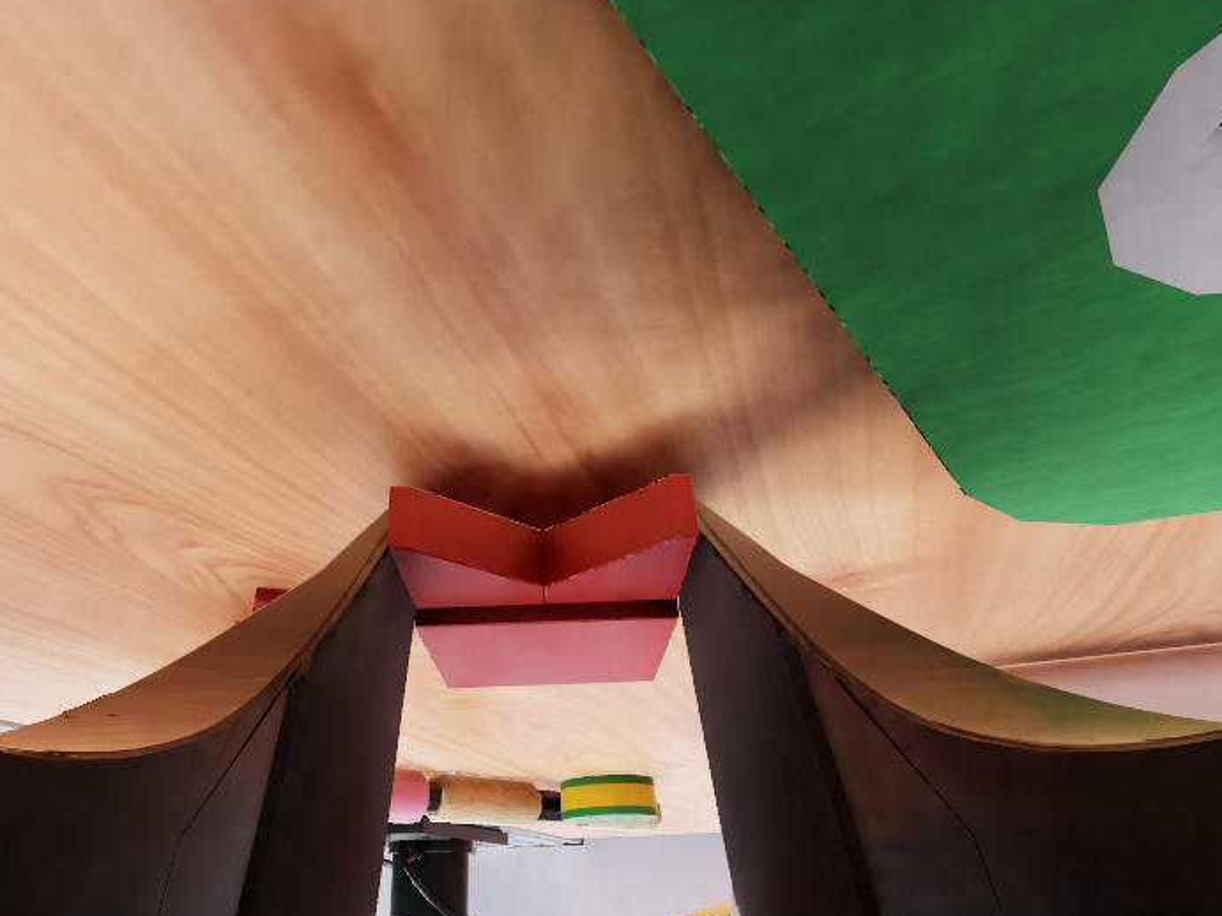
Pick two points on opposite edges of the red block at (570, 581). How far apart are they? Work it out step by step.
Actual size ≈ 4.3 cm
Edges: (407, 589), (684, 576)
Size in the image = √((684 − 407)² + (589 − 576)²) = 277 px
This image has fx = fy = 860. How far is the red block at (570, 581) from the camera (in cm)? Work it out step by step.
Distance from the camera = focal length × actual size ÷ size in the image = 860 × 4.3 ÷ 277 = 13.4 cm
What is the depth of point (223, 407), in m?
0.120
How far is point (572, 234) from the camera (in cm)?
9.0
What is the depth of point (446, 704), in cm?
29.9
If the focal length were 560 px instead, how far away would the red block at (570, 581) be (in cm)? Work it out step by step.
Distance from the camera = focal length × actual size ÷ size in the image = 560 × 4.3 ÷ 277 = 8.7 cm
